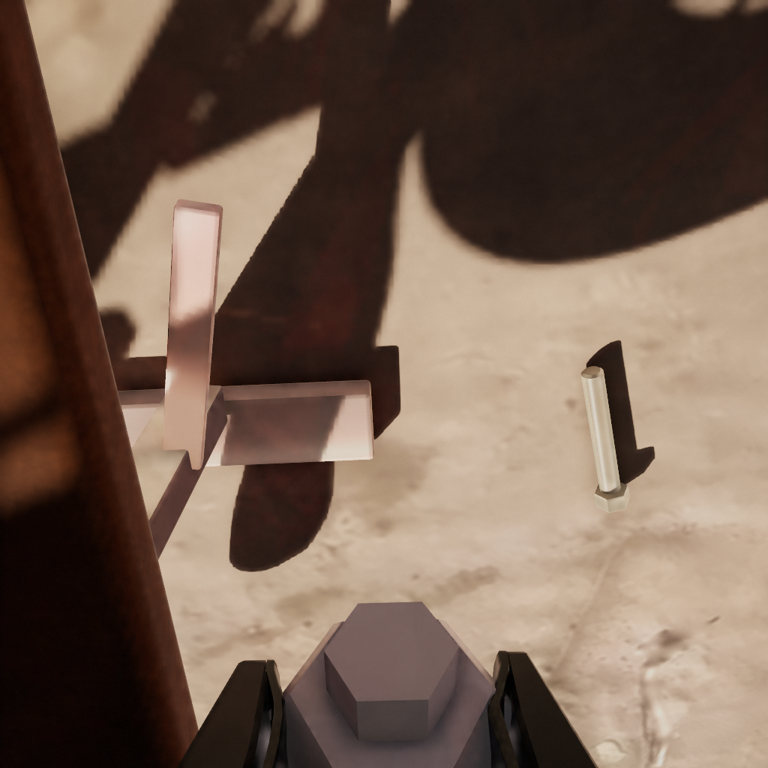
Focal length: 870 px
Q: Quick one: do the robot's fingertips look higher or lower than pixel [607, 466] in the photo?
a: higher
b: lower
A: b
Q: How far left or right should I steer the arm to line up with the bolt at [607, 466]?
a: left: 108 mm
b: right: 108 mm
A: b
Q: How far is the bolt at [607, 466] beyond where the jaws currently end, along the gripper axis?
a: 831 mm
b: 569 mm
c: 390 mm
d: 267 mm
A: d
